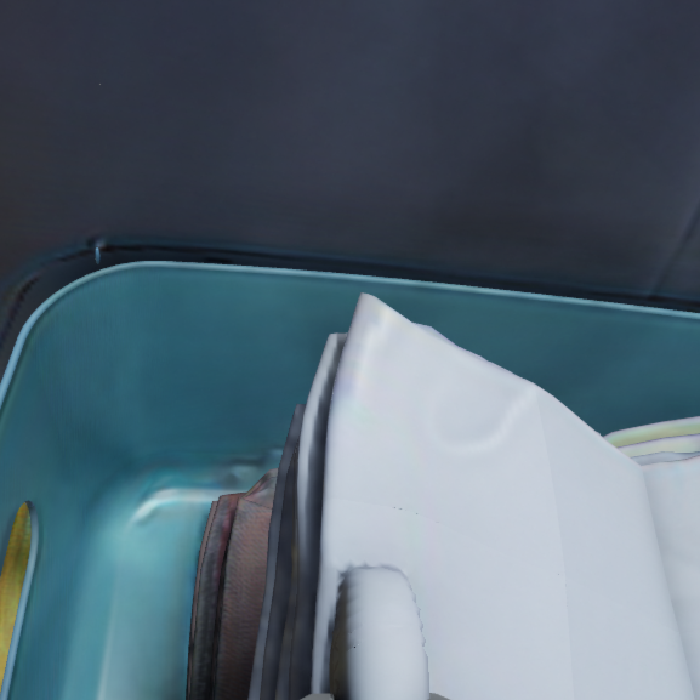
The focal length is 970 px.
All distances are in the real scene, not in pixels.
The distance of the spot at (450, 466) from the spot at (346, 200) is about 14.4 centimeters.
The distance from the camera to the spot at (450, 466) comes out to 14.3 centimeters.
The spot at (346, 200) lies at roughly 27.3 centimeters from the camera.
Of the two, the spot at (306, 347) and the spot at (11, 60), the farther is the spot at (306, 347).
From the lens, the spot at (187, 212) is about 27.7 centimeters away.
Straight-line distance, the spot at (306, 347) to the spot at (524, 279): 7.2 centimeters.
The camera depth at the spot at (602, 357) is 31.8 centimeters.
The depth of the spot at (524, 279) is 30.1 centimeters.
